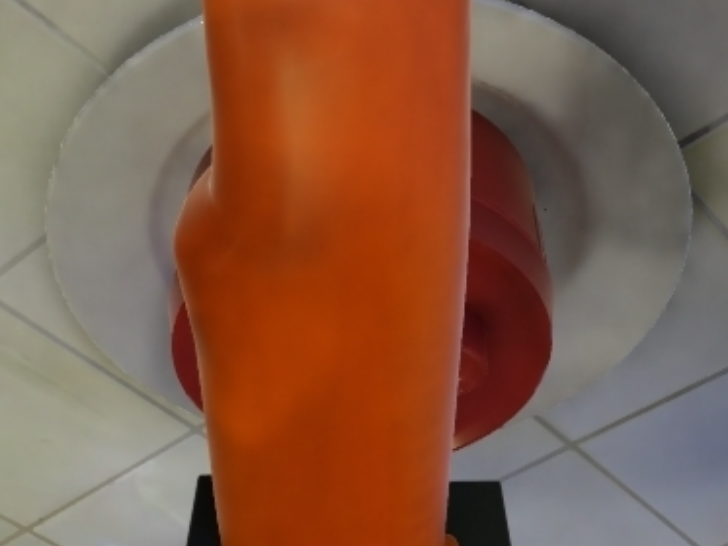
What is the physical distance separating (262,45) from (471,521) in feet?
0.175

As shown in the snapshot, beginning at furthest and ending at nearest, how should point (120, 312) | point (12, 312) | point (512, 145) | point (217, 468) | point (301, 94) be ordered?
point (12, 312), point (120, 312), point (512, 145), point (217, 468), point (301, 94)

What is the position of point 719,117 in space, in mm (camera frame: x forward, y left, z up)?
(416, -115, 50)

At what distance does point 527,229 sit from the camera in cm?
38.4

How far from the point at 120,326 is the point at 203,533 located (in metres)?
0.357

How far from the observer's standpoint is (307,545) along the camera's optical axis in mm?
88

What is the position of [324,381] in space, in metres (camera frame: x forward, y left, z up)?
(0.076, 0.002, -0.006)

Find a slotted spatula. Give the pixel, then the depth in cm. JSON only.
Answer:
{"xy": [287, 273], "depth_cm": 7.1}

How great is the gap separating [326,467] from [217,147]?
0.079ft

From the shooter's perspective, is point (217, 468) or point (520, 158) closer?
point (217, 468)

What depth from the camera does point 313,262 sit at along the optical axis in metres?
0.070

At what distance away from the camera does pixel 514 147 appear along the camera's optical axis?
1.346 ft

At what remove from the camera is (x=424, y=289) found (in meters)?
0.072

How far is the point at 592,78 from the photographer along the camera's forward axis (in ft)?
1.231

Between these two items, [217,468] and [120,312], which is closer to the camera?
[217,468]

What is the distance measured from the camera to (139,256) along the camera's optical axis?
0.433 meters

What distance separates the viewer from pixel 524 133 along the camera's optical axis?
407 mm
